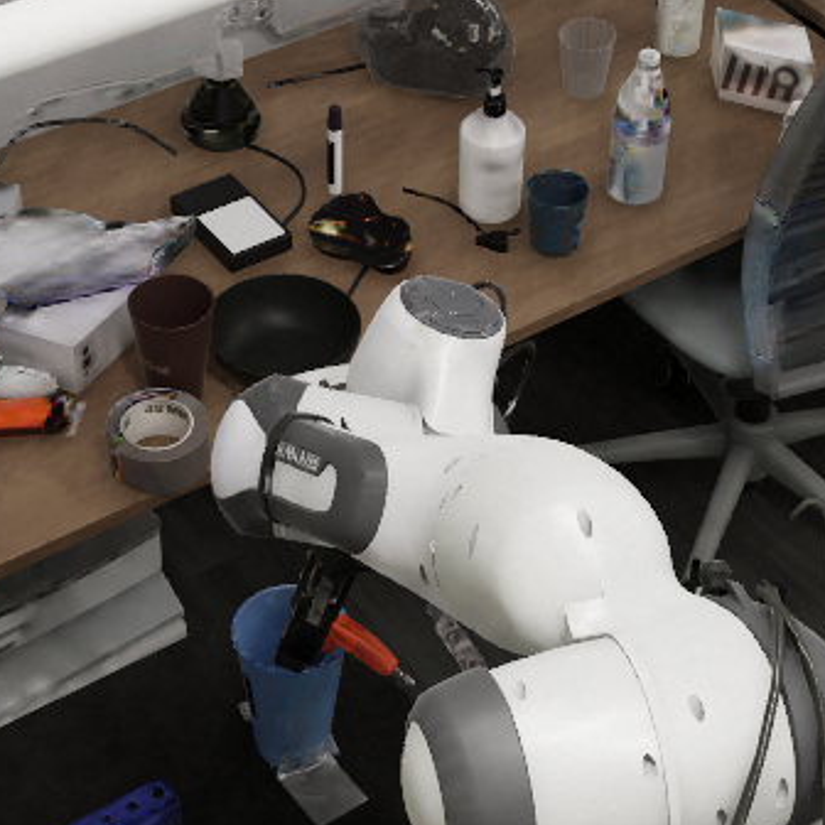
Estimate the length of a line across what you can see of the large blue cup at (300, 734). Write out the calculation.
Physical span ≈ 18.7 cm
Endpoints: (276, 586), (315, 824)
Apparent span = √((315 − 276)² + (824 − 586)²) = 241 px
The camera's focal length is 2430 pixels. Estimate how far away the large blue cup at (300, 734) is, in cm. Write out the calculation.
Distance from the camera = focal length × physical span / apparent span = 2430 × 18.7 / 241 = 188.6 cm
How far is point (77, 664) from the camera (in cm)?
302.6
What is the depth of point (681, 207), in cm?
288.5
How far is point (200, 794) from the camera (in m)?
1.904
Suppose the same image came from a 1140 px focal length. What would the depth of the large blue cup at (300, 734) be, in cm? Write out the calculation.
Distance from the camera = focal length × physical span / apparent span = 1140 × 18.7 / 241 = 88.5 cm
